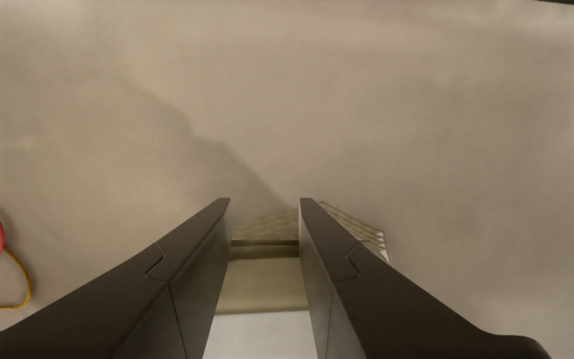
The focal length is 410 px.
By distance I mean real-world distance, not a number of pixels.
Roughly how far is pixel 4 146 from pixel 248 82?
0.096 metres

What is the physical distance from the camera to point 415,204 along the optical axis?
0.568 ft

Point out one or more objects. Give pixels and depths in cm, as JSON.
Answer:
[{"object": "yellow rubber band", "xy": [9, 251], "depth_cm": 17.9}]

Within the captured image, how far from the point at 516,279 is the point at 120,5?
20.8 cm

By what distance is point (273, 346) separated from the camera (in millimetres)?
149

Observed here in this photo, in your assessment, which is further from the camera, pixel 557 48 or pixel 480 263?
pixel 480 263

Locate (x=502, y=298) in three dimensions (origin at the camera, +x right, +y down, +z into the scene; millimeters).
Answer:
(111, 61, 209)

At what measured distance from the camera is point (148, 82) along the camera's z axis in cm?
14.0

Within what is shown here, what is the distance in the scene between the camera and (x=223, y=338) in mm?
146

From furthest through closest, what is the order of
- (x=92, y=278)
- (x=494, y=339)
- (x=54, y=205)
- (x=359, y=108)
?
(x=92, y=278) > (x=54, y=205) > (x=359, y=108) > (x=494, y=339)

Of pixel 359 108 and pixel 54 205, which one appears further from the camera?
pixel 54 205

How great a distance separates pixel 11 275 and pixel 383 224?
17.4 cm

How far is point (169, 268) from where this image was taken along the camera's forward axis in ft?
0.268

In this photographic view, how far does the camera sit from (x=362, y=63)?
0.453ft

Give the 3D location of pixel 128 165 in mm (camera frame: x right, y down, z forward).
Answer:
(-62, -5, 158)

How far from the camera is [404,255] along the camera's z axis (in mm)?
190

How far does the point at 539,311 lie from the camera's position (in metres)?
0.216

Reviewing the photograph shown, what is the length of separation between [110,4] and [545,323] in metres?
0.255
